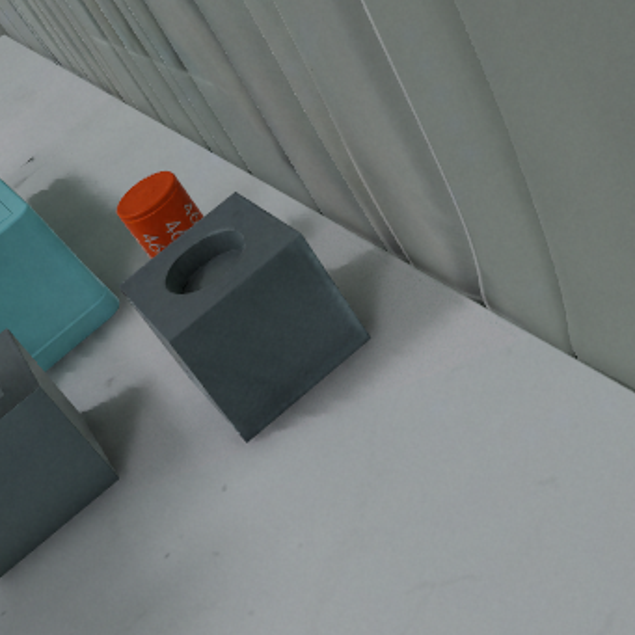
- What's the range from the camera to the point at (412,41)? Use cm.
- 44.9 centimetres
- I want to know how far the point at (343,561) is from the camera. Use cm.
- 53.0 centimetres
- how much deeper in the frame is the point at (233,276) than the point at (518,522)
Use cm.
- 9.8 centimetres
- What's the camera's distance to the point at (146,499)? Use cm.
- 63.3 centimetres
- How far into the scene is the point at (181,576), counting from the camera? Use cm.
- 57.5 centimetres
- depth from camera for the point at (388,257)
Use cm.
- 68.8 centimetres
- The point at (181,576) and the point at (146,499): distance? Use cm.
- 7.0 centimetres
